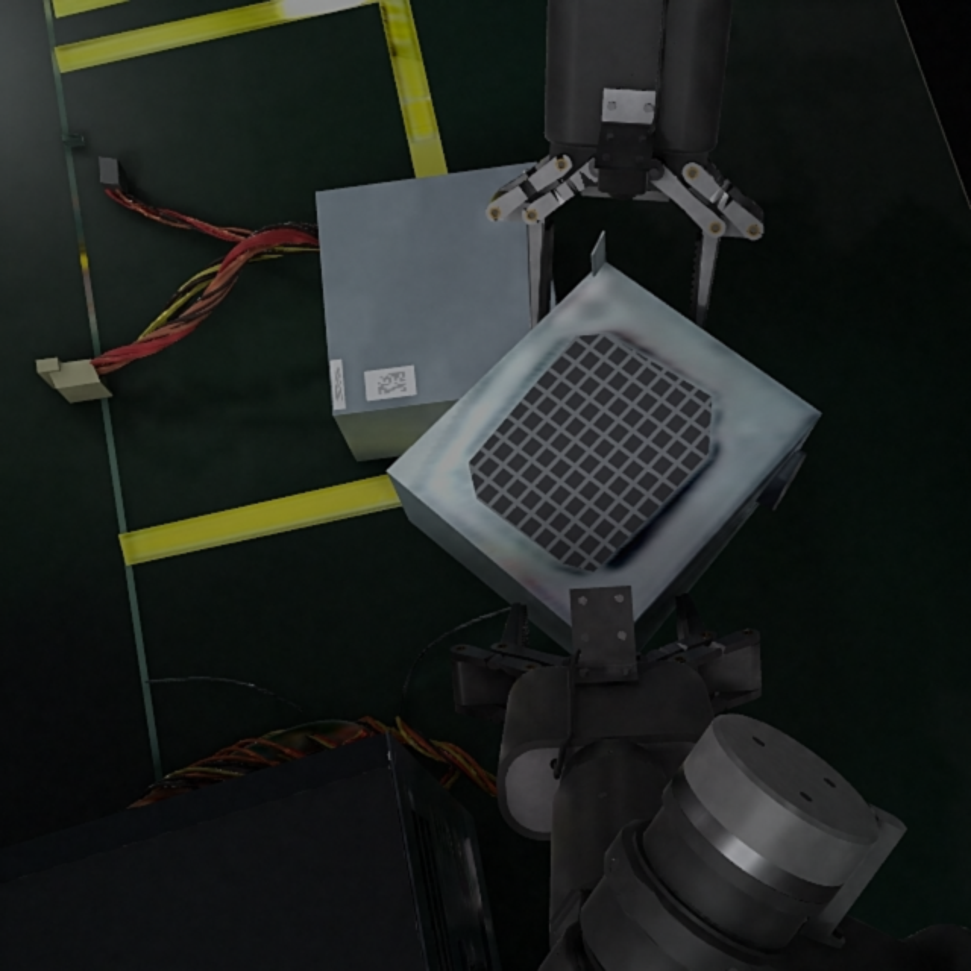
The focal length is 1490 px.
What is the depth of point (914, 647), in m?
0.901
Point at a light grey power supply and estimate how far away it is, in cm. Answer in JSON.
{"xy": [502, 486], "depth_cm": 74.9}
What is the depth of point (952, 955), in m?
0.464
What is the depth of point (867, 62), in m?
1.025
